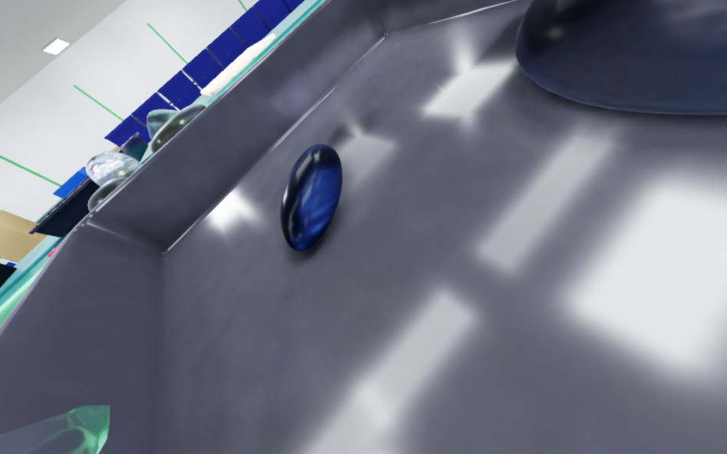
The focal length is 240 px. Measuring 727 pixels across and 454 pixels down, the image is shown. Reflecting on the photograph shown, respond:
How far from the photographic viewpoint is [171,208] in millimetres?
187

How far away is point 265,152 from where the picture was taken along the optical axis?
208 millimetres

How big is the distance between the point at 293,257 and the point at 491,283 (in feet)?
0.268

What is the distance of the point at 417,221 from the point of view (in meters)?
0.089

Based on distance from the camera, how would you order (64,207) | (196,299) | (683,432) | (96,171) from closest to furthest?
(683,432) < (196,299) < (96,171) < (64,207)

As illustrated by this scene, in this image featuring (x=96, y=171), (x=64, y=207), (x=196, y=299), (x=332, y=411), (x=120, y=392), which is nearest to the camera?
(x=332, y=411)

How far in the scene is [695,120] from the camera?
6.3 centimetres

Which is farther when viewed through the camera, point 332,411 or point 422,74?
point 422,74

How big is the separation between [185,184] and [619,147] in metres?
0.243

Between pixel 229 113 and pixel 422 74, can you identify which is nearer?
pixel 422 74

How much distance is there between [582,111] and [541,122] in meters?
0.011

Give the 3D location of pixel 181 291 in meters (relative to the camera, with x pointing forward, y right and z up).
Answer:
(0.147, -0.111, -0.039)

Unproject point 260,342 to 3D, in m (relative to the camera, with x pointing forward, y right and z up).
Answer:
(0.094, -0.040, -0.044)

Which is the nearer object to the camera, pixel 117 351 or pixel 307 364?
pixel 307 364

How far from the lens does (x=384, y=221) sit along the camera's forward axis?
0.319 feet

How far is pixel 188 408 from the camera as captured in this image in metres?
0.093

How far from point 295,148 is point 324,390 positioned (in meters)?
0.163

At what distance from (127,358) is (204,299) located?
0.116 ft

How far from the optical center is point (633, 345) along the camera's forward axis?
0.047 meters

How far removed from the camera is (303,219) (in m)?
0.101

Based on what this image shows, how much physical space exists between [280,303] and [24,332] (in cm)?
9.7

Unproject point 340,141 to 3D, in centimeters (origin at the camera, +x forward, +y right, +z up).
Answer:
(15.5, -1.5, 5.6)

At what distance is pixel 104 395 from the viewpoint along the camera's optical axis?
0.298 ft
